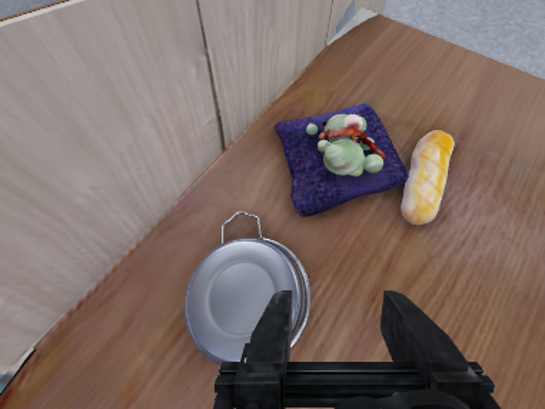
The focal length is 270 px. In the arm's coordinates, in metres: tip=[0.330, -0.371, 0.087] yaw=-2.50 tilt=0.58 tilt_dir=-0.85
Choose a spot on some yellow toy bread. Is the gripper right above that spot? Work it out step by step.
Yellow toy bread: at (432, 179)
Where the gripper would land: (328, 305)
Gap right in the picture ≈ 0.092 m
Gap up in the picture ≈ 0.098 m
Picture right, in the arm's axes = (cos(yaw), sin(yaw)) = (cos(-2.50), sin(-2.50)) = (-0.801, -0.598)
Picture up, in the arm's axes = (-sin(yaw), cos(yaw)) = (0.598, -0.801)
Move = gap right × picture right + gap up × picture up = 0.092 × (-0.801, -0.598) + 0.098 × (0.598, -0.801) = (-0.015, -0.134) m
New position = tip + move = (0.330, -0.371) + (-0.015, -0.134) = (0.315, -0.505) m
Distance to move = √((-0.015)² + (-0.134)²) = 0.135 m
Lined up (within 0.02 m)? 0.135 ≥ 0.02, so no
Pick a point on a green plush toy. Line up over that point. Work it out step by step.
Green plush toy: at (351, 160)
Where the gripper would land: (328, 305)
Gap right in the picture ≈ 0.021 m
Gap up in the picture ≈ 0.110 m
Picture right, in the arm's axes = (cos(yaw), sin(yaw)) = (cos(-2.50), sin(-2.50)) = (-0.801, -0.598)
Picture up, in the arm's axes = (-sin(yaw), cos(yaw)) = (0.598, -0.801)
Move = gap right × picture right + gap up × picture up = 0.021 × (-0.801, -0.598) + 0.110 × (0.598, -0.801) = (0.049, -0.101) m
New position = tip + move = (0.330, -0.371) + (0.049, -0.101) = (0.379, -0.472) m
Distance to move = √(0.049² + (-0.101)²) = 0.112 m
Lined up already (within 0.02 m)? 0.112 ≥ 0.02, so no
